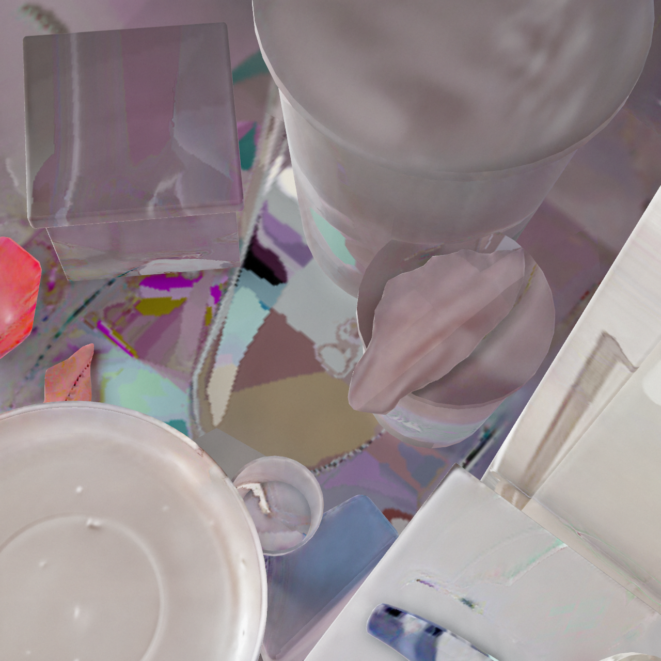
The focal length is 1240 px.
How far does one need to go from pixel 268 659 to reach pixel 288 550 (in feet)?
0.455

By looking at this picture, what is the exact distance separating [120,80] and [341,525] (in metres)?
0.608

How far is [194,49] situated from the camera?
151.3 centimetres

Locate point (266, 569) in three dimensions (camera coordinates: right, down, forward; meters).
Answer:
(-0.064, 0.239, 1.247)

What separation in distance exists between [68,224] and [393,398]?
0.442m

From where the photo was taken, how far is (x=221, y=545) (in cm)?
118.2

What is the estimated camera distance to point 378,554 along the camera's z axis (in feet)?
4.130

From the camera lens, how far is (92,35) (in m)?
1.515

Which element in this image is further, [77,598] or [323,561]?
[323,561]

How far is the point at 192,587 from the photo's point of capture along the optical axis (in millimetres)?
1171

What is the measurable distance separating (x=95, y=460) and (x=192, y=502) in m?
0.105

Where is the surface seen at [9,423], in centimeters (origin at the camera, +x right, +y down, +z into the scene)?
(-30.6, 8.9, 118.3)

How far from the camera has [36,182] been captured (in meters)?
1.443

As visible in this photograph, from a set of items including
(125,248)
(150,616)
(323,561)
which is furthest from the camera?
(125,248)

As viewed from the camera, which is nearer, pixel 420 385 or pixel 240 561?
pixel 240 561

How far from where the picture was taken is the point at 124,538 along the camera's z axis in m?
1.186

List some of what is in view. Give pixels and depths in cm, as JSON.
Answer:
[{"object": "grey box", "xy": [128, 207], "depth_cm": 143.6}, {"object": "rag", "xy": [419, 331], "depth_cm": 132.7}]

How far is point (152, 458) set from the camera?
1206 mm
